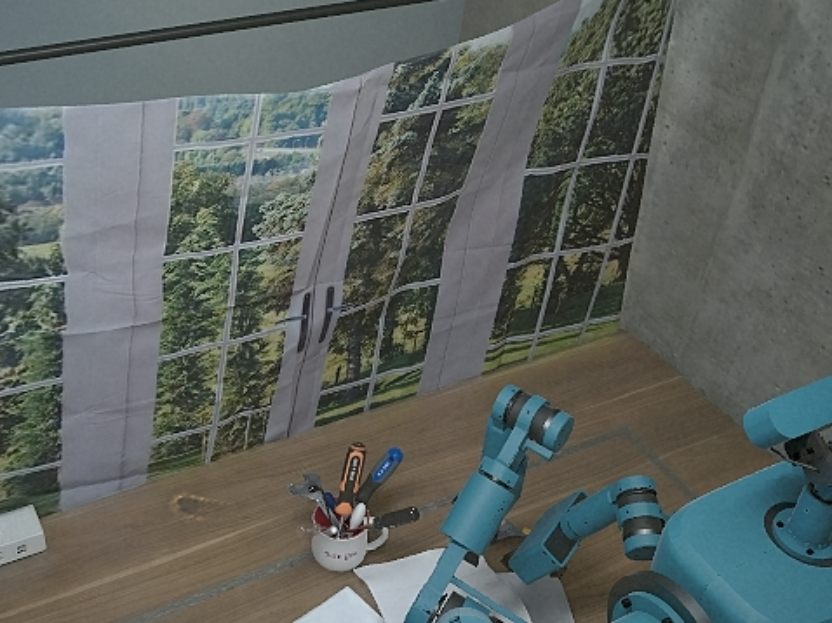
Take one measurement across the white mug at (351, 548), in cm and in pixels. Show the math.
Actual size ~ 10.8 cm
Opposite edges: (311, 550), (374, 548)
Size in pixels = sqrt((374 - 311)**2 + (550 - 548)**2) = 63 px
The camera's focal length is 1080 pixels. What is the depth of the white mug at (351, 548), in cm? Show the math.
Distance from the camera = focal length * actual size / size in pixels = 1080 * 10.8 / 63 = 185.1 cm
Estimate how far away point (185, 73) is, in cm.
239.7
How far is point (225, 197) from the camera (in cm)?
158.7
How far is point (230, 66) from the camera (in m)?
2.444
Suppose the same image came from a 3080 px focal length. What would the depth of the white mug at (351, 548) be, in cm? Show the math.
Distance from the camera = focal length * actual size / size in pixels = 3080 * 10.8 / 63 = 528.0 cm
